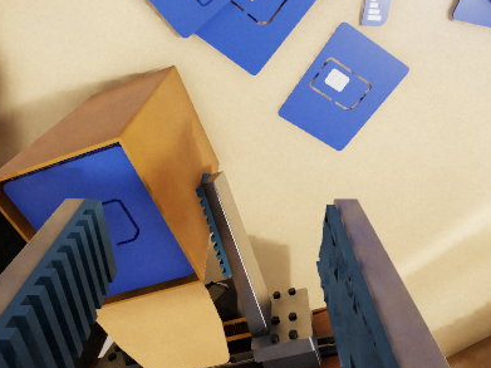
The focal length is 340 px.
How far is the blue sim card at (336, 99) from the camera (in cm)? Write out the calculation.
True span ≈ 5.5 cm
Opposite edges: (311, 135), (377, 44)
Span in pixels = √((377 - 311)² + (135 - 44)²) = 112 px
Distance from the camera = focal length × true span / span in pixels = 340 × 5.5 / 112 = 16.7 cm
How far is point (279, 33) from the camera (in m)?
0.160
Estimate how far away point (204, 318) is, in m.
0.130
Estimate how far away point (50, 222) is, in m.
0.076
